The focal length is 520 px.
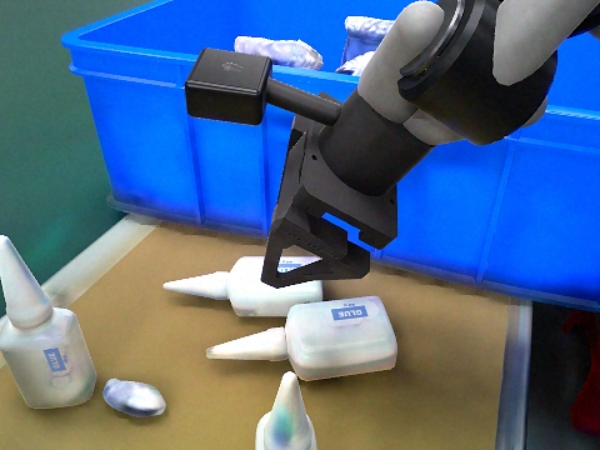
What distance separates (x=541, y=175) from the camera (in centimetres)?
39.9

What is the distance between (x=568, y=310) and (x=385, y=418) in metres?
1.450

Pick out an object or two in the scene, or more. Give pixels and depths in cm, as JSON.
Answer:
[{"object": "white glue bottle", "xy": [353, 339], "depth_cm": 38.6}]

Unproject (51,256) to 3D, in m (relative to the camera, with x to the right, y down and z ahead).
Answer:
(-0.244, 0.031, 0.533)

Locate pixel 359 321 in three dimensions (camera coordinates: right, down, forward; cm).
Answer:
(4.6, 7.4, 40.0)

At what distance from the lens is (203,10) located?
2.225 feet

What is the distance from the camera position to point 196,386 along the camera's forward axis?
39.6 centimetres

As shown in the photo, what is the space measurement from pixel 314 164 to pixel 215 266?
241 millimetres

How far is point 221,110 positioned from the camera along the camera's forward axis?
28.6cm

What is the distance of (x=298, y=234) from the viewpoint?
29.5 cm

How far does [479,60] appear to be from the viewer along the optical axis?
0.693 ft

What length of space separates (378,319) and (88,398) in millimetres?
218

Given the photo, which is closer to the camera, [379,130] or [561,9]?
[561,9]

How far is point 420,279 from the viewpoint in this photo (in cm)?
49.4

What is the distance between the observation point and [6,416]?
378 mm

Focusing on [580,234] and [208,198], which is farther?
[208,198]

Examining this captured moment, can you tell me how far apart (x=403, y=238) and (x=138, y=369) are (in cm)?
25.1

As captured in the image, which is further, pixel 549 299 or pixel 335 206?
pixel 549 299
